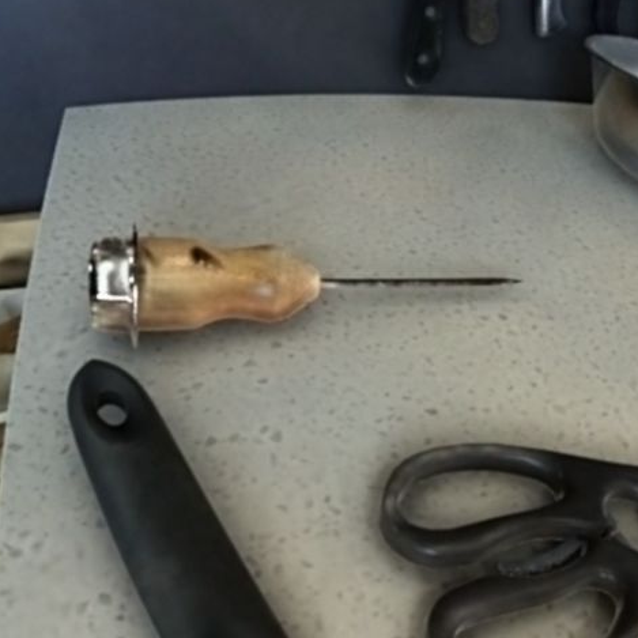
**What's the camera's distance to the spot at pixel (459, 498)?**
About 18.5 cm

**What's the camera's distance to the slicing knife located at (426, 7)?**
About 40.8 cm

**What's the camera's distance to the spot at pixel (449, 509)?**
About 18.2 cm

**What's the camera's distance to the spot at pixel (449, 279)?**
About 25.9 cm

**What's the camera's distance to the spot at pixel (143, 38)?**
About 39.6 cm

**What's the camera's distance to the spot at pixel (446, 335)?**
About 24.6 cm

